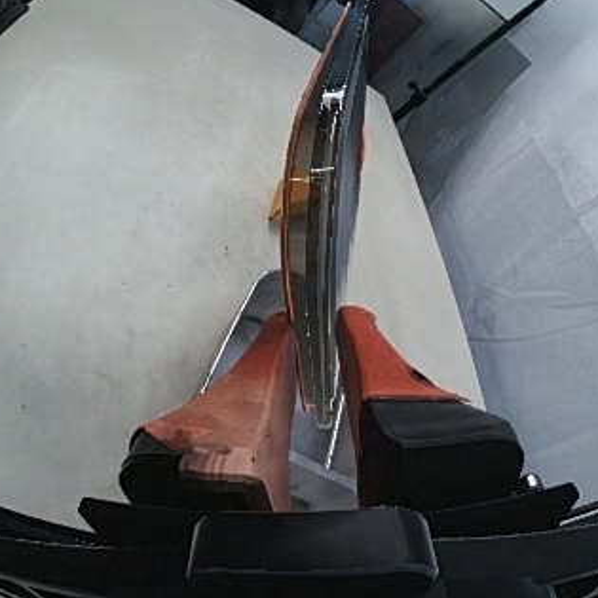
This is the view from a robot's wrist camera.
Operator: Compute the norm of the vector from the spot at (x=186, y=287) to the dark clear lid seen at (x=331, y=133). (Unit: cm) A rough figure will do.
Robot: I'd say 26 cm.
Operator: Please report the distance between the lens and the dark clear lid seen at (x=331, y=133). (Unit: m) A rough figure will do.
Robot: Approximately 0.08 m.
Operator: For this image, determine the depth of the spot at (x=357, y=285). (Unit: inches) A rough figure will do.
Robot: I'd say 18 in.
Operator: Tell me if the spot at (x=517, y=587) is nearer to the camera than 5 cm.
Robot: yes
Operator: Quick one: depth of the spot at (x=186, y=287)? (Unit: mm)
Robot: Its depth is about 318 mm.
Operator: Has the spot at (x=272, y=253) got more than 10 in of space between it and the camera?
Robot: yes
